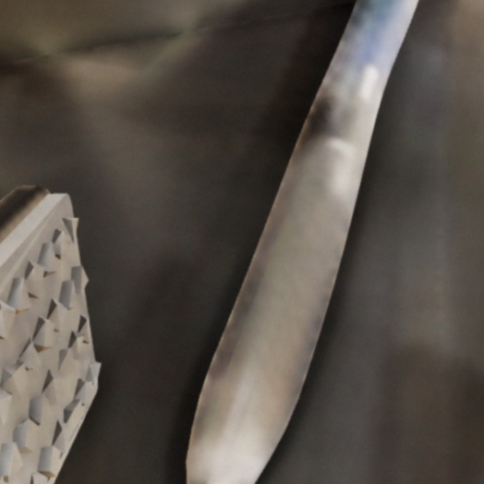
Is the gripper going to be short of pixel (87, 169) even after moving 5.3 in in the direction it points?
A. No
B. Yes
A
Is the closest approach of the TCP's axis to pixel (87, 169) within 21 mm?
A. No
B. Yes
A
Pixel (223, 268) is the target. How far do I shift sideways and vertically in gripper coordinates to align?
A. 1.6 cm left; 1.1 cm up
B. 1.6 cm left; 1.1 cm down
B
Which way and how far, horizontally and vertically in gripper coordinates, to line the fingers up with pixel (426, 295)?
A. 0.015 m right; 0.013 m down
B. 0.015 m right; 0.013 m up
A
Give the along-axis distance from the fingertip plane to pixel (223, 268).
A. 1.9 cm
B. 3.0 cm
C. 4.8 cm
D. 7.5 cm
B
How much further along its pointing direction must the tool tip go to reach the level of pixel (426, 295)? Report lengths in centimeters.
2.5 cm
